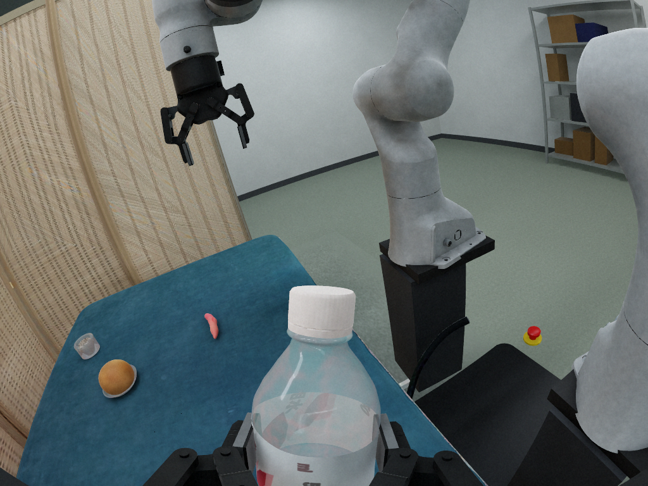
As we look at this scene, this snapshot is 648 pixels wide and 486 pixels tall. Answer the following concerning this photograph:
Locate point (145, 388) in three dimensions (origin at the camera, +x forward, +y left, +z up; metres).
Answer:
(0.481, 0.323, -0.263)

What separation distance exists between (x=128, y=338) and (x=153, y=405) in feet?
0.870

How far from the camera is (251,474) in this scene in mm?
99

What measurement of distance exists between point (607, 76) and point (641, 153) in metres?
0.060

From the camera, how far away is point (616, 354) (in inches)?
8.17

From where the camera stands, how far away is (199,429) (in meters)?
0.389

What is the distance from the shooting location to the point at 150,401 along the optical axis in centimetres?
45.1

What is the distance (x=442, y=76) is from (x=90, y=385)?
86.3 cm

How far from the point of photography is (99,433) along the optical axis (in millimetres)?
386

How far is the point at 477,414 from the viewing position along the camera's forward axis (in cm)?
82.5

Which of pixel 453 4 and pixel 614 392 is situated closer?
pixel 614 392

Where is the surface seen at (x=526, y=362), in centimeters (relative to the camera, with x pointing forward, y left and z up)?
(92.7, -71.5, -42.0)

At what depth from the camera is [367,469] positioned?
136mm

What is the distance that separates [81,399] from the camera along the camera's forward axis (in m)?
0.463

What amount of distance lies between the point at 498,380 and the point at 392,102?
943 millimetres

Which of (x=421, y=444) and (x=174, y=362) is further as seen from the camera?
(x=174, y=362)

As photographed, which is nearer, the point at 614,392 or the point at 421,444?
the point at 614,392
